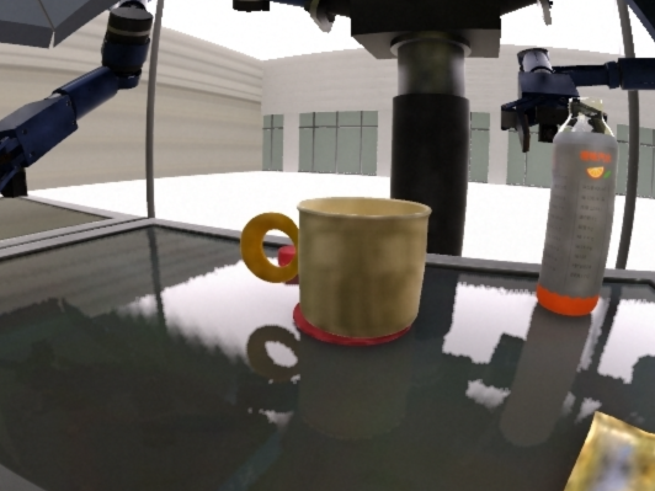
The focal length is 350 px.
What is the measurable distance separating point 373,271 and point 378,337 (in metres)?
0.05

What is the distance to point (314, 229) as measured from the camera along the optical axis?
0.21 m

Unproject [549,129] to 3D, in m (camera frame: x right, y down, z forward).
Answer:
(0.291, -0.142, 0.369)

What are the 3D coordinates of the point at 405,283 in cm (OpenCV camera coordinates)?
(4.8, 2.4, 20.9)

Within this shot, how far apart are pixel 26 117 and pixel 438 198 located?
0.61 metres

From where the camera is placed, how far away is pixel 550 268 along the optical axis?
24.0 cm

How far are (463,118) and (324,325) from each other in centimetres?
51.8

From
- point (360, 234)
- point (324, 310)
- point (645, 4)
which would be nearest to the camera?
point (360, 234)

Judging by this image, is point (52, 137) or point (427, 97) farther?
point (427, 97)

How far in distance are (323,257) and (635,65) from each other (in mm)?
625

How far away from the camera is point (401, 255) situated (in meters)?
0.20

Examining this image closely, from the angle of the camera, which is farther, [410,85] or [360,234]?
[410,85]

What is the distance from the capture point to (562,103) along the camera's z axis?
0.33 m

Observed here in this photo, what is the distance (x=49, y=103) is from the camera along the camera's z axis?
0.24 m

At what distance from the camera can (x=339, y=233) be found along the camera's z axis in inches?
7.81

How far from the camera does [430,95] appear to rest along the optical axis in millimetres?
555

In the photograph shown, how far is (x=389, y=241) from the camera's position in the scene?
0.20 m
